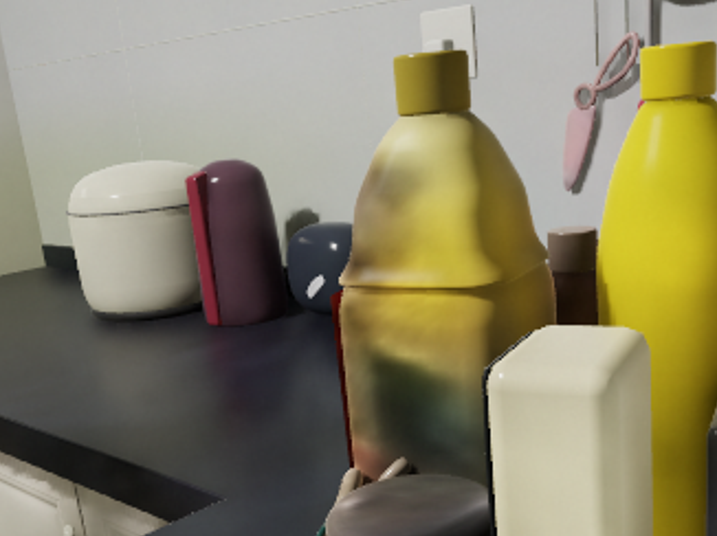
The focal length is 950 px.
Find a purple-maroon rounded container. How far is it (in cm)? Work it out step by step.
Position in the image: (229, 194)
Edges: (224, 158), (248, 324)
Size in the image = sqrt((248 - 224)^2 + (324 - 158)^2) = 168 px
True size: about 23.6 cm
Depth = focal length * true size / size in the image = 950 * 23.6 / 168 = 133.5 cm
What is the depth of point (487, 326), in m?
0.432
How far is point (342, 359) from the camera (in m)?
0.489
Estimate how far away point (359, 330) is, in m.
0.460
